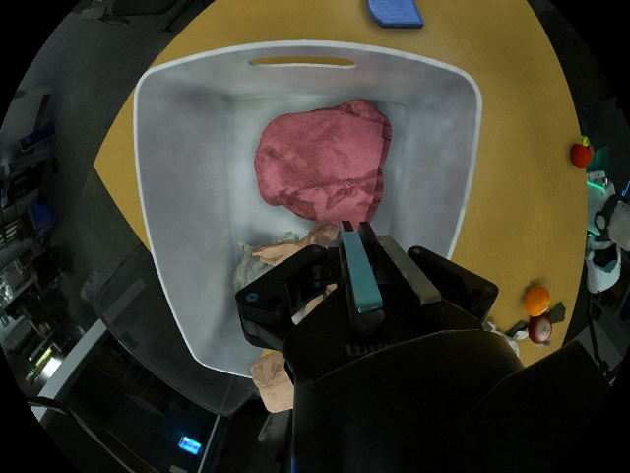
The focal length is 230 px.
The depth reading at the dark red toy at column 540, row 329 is 0.348 metres.
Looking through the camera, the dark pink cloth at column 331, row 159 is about 0.242 metres away.
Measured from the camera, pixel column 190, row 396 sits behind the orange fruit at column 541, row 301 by 0.089 metres.
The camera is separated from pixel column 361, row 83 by 0.197 metres.
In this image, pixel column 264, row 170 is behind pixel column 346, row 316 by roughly 0.193 metres.
